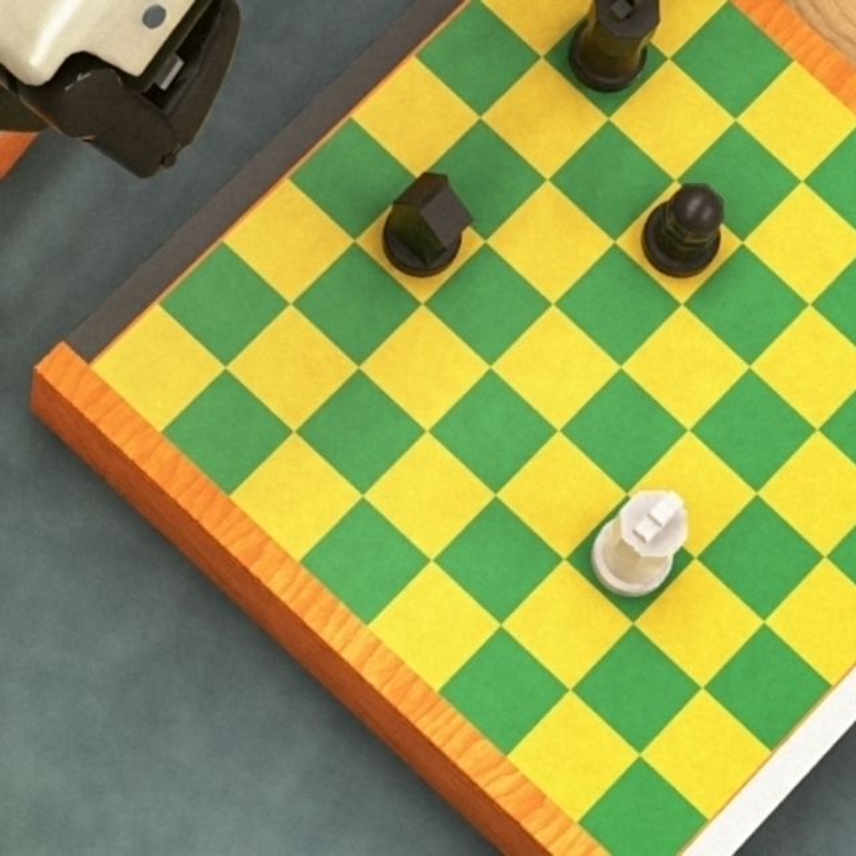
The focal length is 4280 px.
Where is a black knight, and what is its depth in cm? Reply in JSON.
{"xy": [408, 245], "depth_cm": 118.6}
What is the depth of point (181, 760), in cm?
119.0
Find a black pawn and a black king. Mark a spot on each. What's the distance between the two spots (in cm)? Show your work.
Black pawn: pixel (698, 220), depth ≈ 117.8 cm
Black king: pixel (605, 46), depth ≈ 119.0 cm
Offset in the image plane ≈ 5.5 cm
Depth offset = 119.0 - 117.8 = 1.2 cm
Total distance = √(offset in the image plane² + depth offset²) = √(5.5² + 1.2²) = 5.6 cm
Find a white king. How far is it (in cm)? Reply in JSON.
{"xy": [641, 566], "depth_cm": 115.4}
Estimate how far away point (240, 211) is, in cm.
119.1
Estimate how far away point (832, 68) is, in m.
1.23
